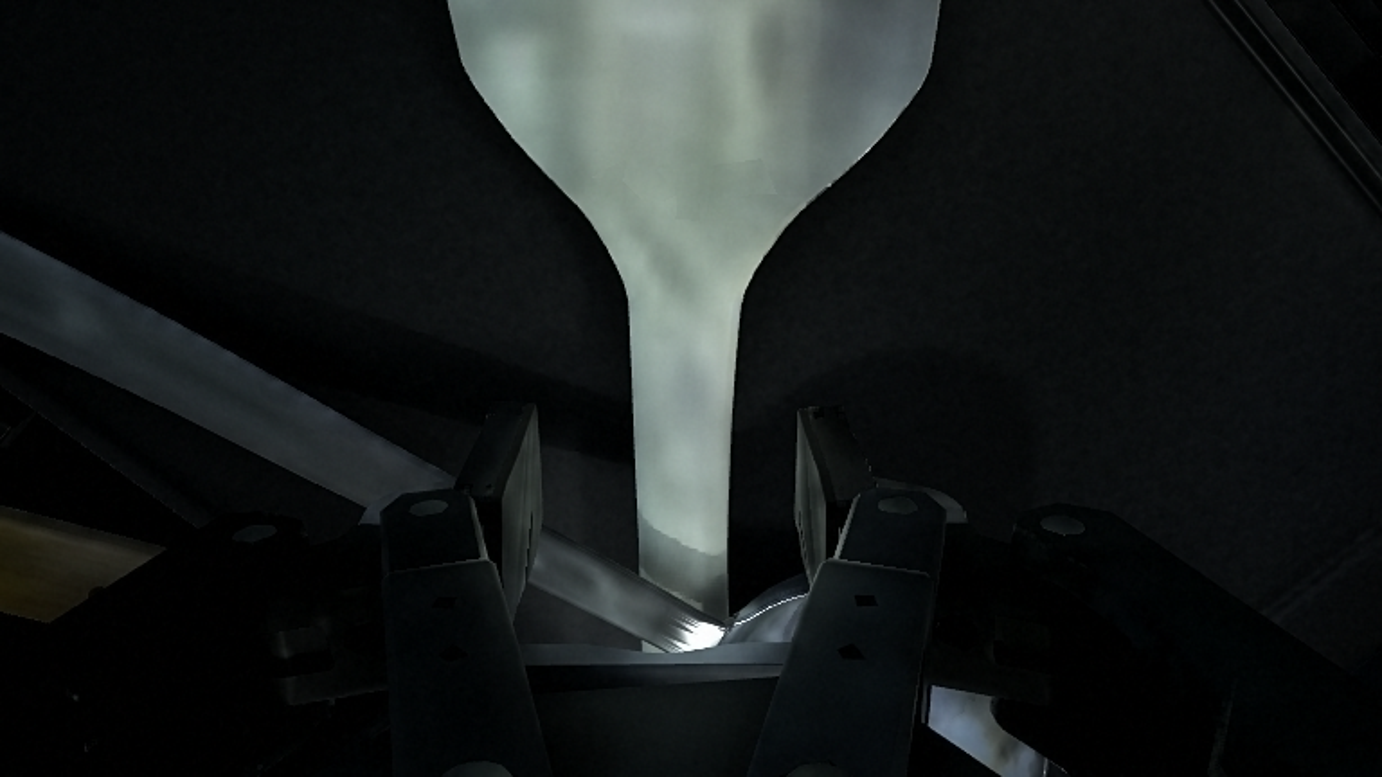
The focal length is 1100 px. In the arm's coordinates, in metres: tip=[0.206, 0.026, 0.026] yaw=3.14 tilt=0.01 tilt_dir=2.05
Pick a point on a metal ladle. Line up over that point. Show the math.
Metal ladle: at (103, 317)
Spot straight below the gripper: (673, 378)
Error right in the image: about -0.113 m
Error up in the image: about 0.012 m
Image right, in the arm's axes = (cos(yaw), sin(yaw)) = (cos(3.14), sin(3.14)) = (-1.000, 0.002)
Image up, in the arm's axes = (-sin(yaw), cos(yaw)) = (-0.002, -1.000)
Move = error right * image right + error up * image up = -0.113 * (-1.000, 0.002) + 0.012 * (-0.002, -1.000) = (0.113, -0.012) m
New position = tip + move = (0.206, 0.026) + (0.113, -0.012) = (0.319, 0.014) m
Distance to move = sqrt(0.113^2 + (-0.012)^2) = 0.114 m
Lined up already (within 0.02 m)? 0.114 >= 0.02, so no
